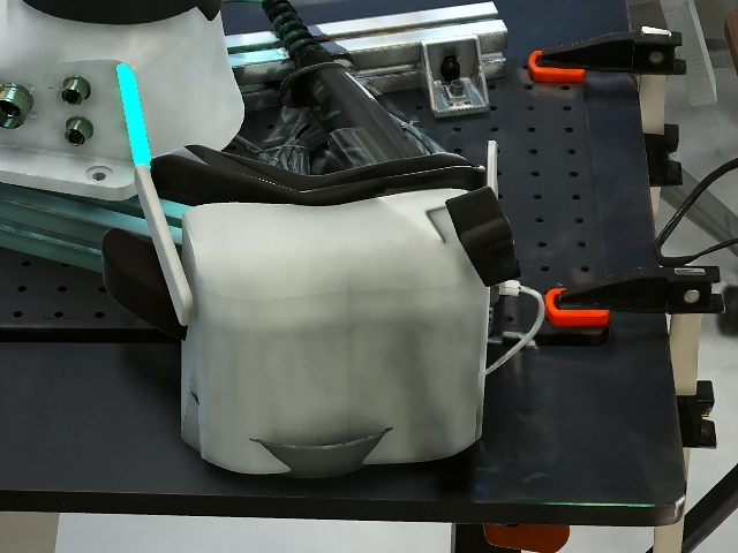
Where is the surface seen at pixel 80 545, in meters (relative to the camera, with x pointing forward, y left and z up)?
(2.571, 0.284, -0.265)

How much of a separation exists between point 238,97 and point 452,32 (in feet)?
0.621

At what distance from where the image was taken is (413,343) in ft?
4.746

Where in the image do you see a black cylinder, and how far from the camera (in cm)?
(323, 82), 170.9 cm

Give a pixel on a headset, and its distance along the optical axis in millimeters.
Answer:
[328, 307], 1429 millimeters

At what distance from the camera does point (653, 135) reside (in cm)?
184.4

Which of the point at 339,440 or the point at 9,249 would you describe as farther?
the point at 9,249

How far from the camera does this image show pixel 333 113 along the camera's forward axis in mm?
1690

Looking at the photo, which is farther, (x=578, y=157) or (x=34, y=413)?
(x=578, y=157)

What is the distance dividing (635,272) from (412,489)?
0.207 m

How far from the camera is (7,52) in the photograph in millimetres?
1594

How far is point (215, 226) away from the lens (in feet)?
4.758

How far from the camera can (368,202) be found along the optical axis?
4.802ft

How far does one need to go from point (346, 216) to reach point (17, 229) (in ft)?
0.933

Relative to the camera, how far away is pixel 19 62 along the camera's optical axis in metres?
1.593

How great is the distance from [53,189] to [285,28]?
0.760ft

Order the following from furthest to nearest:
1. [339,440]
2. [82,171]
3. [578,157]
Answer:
[578,157] → [82,171] → [339,440]

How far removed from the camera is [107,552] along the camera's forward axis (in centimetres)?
256.4

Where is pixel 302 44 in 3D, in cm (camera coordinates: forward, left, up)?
(174.6, 4.4, 15.5)
